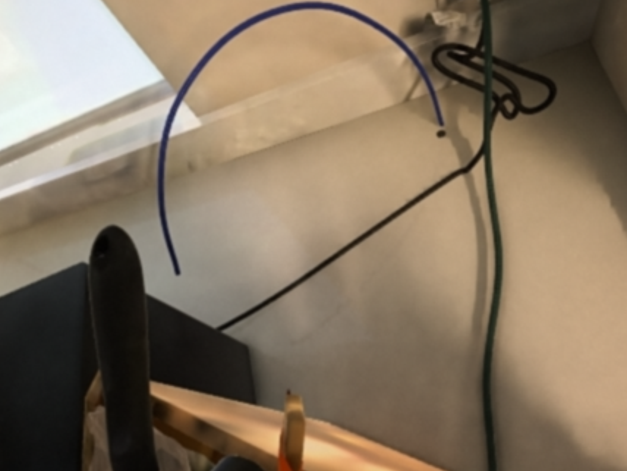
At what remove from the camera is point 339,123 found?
77.3 centimetres

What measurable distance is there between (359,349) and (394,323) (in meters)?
0.061

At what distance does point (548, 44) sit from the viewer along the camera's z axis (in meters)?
0.680

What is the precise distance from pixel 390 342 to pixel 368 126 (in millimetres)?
377

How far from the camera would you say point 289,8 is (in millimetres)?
446

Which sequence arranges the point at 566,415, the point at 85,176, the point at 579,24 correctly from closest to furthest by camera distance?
the point at 566,415
the point at 579,24
the point at 85,176

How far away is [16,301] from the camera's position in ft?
1.213

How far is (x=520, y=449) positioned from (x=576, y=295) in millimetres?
195

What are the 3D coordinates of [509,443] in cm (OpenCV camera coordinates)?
(22.1, 23.8, 47.0)

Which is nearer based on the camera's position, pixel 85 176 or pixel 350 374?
pixel 350 374

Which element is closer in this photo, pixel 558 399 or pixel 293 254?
pixel 558 399

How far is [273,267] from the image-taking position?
68.0cm

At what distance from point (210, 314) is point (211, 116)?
1.129ft

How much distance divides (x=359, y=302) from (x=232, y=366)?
0.202m

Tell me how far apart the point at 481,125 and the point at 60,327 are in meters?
0.627

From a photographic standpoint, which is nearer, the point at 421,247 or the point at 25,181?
the point at 421,247

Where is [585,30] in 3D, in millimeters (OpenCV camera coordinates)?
(391, -292, 666)

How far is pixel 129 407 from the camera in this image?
0.171 meters

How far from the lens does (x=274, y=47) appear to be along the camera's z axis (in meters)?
0.656

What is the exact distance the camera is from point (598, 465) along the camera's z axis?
0.438 meters

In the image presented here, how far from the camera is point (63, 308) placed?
0.345 metres

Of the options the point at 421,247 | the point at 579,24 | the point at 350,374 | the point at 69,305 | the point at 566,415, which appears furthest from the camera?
the point at 579,24

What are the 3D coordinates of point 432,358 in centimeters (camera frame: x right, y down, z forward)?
(15.3, 16.1, 53.8)
